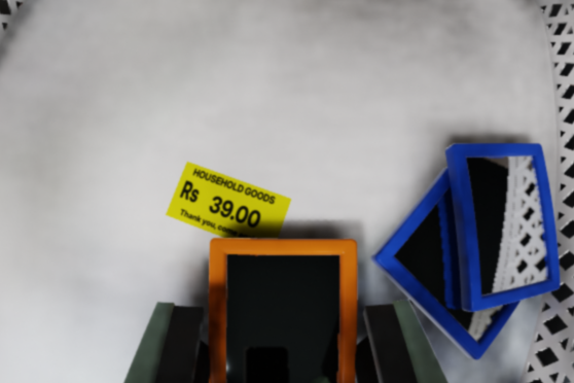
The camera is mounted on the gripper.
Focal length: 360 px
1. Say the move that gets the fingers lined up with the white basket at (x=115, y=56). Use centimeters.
6 to the left and 6 up
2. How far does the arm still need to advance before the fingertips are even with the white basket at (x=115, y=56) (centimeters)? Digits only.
7
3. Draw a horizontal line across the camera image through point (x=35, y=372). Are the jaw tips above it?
yes
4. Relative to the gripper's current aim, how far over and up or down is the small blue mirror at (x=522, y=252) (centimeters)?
8 to the right and 1 up
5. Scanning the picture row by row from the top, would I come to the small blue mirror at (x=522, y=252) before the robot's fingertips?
yes
